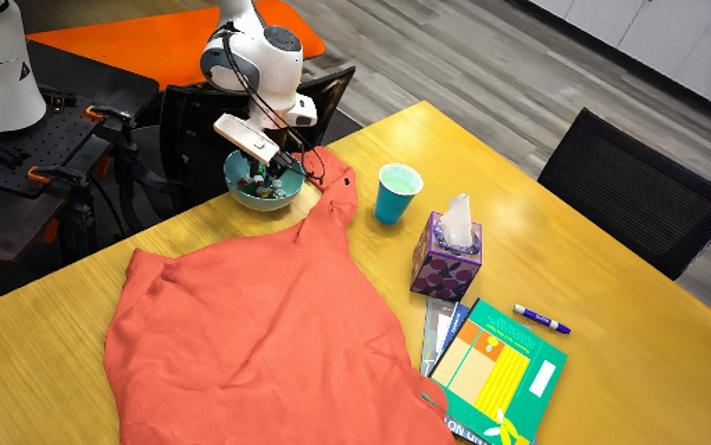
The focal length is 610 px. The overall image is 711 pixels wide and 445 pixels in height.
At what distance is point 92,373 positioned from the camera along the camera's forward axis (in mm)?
978

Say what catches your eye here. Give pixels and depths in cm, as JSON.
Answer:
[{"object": "blue booklet", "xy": [454, 326], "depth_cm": 119.7}, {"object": "light blue bowl", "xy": [238, 163], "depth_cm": 134.0}, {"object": "teal cup", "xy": [397, 195], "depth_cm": 128.0}, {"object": "green booklet", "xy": [508, 358], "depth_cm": 116.6}, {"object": "purple tissue box", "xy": [443, 263], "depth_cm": 117.6}, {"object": "grey magazine", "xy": [431, 340], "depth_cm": 117.0}]

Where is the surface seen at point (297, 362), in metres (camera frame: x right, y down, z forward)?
(-0.101, 0.245, 1.068)

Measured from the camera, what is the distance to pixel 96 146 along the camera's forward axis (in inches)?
49.67

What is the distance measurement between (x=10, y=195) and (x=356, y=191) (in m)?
0.70

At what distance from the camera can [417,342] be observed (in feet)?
3.82

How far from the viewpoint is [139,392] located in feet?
3.06

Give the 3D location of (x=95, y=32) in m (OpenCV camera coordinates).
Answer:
(-0.959, -0.698, 2.246)

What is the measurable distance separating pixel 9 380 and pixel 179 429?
11.09 inches

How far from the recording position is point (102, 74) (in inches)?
56.03

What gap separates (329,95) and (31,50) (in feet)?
2.31

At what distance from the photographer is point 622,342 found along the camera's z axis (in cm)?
128.6

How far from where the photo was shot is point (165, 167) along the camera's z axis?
146.1 centimetres

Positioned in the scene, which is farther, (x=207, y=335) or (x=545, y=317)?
(x=545, y=317)

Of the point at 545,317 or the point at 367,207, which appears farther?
the point at 367,207

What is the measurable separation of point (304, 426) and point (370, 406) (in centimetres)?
12.0

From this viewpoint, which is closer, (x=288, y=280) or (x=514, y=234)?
(x=288, y=280)

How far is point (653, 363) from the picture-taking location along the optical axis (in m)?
1.27
